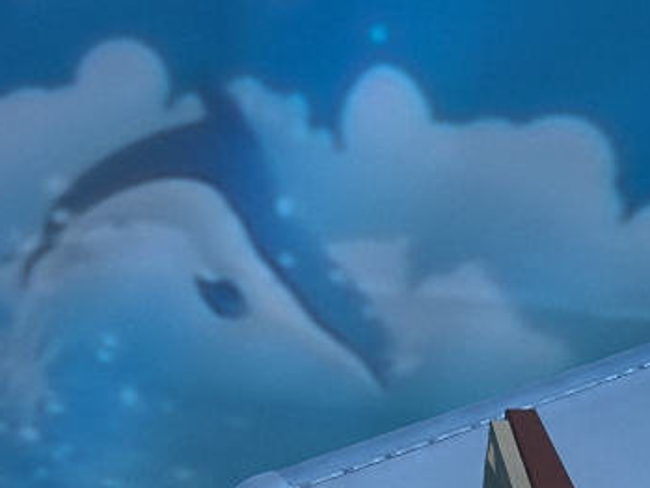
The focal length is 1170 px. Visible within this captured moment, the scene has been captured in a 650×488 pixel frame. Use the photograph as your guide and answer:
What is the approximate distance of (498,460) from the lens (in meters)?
0.132

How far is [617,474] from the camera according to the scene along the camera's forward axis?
0.766 ft

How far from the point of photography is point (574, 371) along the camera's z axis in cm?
26.2

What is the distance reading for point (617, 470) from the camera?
9.23 inches

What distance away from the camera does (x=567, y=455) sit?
0.238 metres

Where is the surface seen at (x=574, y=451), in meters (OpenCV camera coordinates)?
(0.050, 0.042, 0.239)

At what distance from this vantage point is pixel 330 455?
0.772 ft

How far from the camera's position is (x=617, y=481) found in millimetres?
232

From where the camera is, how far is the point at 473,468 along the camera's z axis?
23.3cm

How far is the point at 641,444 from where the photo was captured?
241mm
